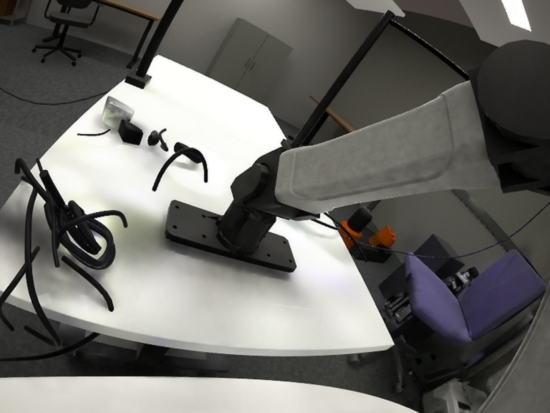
Give the depth of point (57, 184) relative to the camera. -> 26.7 cm
Give the depth of the purple chair near (472, 321) relative to the camera. -> 113.9 cm
Give the depth of point (91, 135) relative to the camera. -> 37.3 cm
